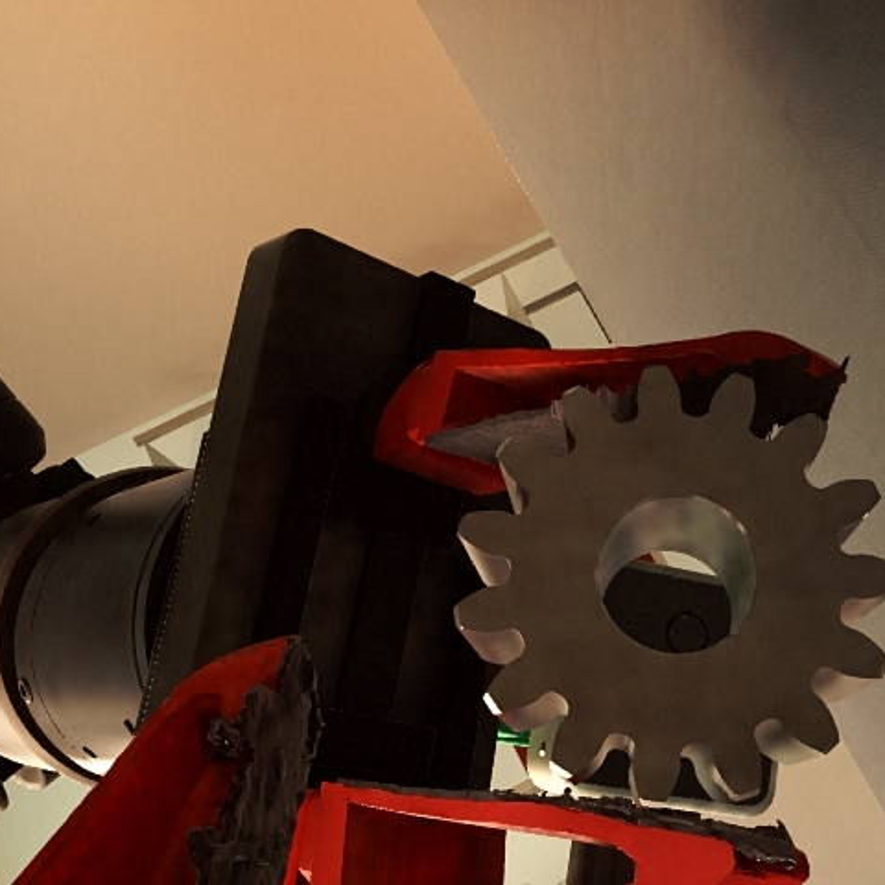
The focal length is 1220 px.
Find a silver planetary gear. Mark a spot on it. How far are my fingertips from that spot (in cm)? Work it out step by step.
Where the fingertips would meet: at (718, 726), depth ≈ 10.1 cm
Silver planetary gear: at (561, 624), depth ≈ 11.4 cm
Ahead = object depth − fingertip depth = 11.4 − 10.1 = 1.3 cm
Right of the fingertips ≈ -1.4 cm
Down from the fingertips ≈ -0.7 cm
Total distance = √(ahead² + right² + down²) = √(1.3² + (-1.4)² + (-0.7)²) = 2.0 cm
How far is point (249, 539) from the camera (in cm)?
16.7
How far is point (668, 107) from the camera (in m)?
0.481
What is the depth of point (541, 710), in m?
0.121
